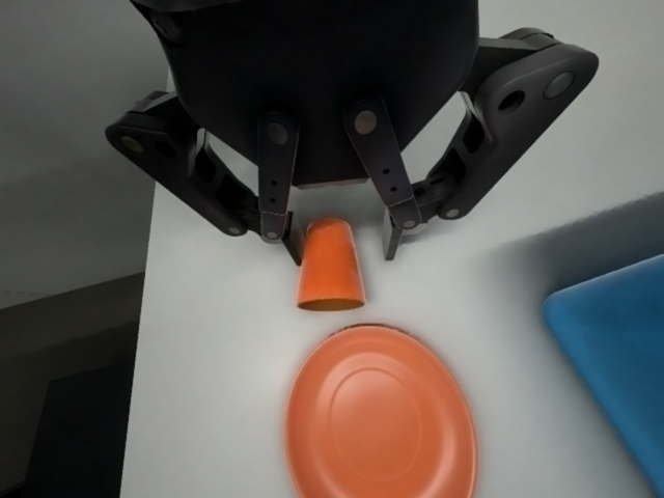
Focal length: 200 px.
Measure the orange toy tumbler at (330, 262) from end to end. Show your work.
True size ≈ 6.3 cm
Opposite edges: (330, 217), (330, 310)
Size in the image = 310 - 217 = 93 px
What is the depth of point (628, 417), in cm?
9.0
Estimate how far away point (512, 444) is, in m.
0.102
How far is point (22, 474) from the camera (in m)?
0.685
